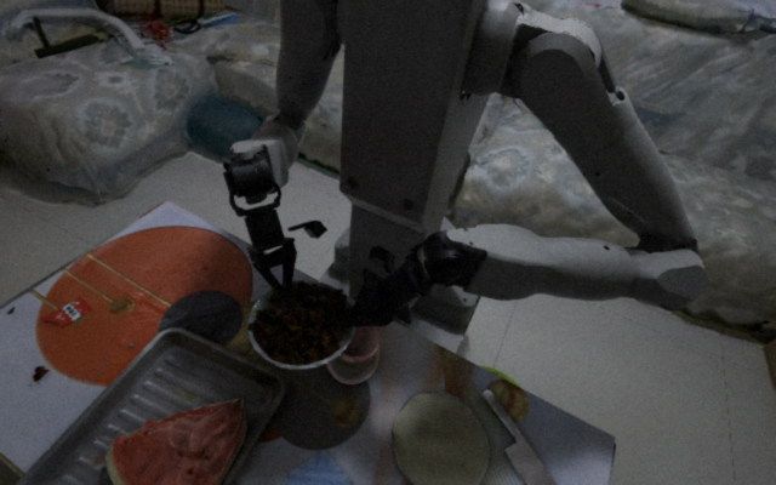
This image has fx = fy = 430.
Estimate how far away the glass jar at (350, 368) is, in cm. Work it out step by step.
Real size ~ 9.4 cm
Endpoints: (332, 374), (378, 361)
Size in pixels = sqrt((378 - 332)**2 + (374 - 361)**2) = 48 px
Distance = focal length * real size / size in pixels = 430 * 9.4 / 48 = 84.2 cm
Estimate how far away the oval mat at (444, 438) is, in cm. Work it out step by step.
Real size ~ 18.0 cm
Endpoints: (392, 438), (487, 438)
Size in pixels = 487 - 392 = 95 px
Distance = focal length * real size / size in pixels = 430 * 18.0 / 95 = 81.5 cm
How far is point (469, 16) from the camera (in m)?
0.576
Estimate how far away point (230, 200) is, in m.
0.722
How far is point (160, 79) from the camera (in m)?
1.924
